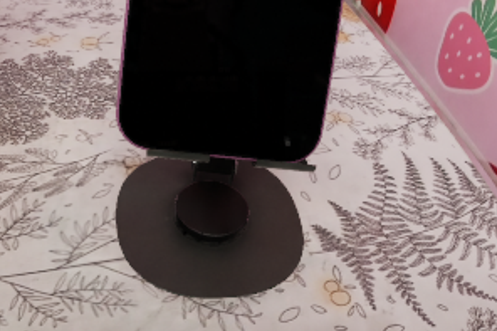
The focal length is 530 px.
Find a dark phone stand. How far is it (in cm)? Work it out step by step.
Location: (198, 227)
Endpoints: (115, 219), (303, 233)
Apparent span = sqrt((303 - 115)**2 + (233 - 219)**2) = 189 px
Real span ~ 8.4 cm
Depth = focal length * real span / apparent span = 530 * 8.4 / 189 = 23.6 cm
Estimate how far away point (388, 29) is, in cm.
47.9
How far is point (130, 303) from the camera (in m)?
0.200
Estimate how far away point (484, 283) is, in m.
0.227
